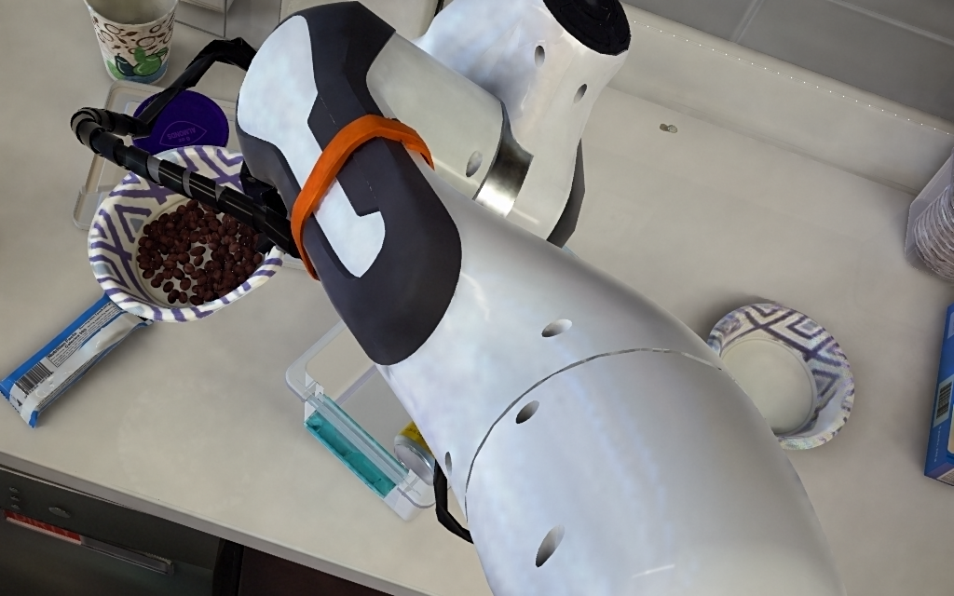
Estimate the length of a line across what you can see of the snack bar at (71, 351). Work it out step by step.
Physical size ≈ 4.1 cm
Endpoints: (57, 335), (88, 370)
Apparent size = √((88 - 57)² + (370 - 335)²) = 47 px
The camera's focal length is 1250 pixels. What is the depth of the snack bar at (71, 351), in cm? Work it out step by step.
Depth = focal length × physical size / apparent size = 1250 × 4.1 / 47 = 109.0 cm
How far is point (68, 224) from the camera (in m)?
1.143
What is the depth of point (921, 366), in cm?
126.1
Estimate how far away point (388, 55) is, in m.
0.590
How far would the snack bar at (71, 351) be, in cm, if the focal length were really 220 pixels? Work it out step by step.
Depth = focal length × physical size / apparent size = 220 × 4.1 / 47 = 19.2 cm
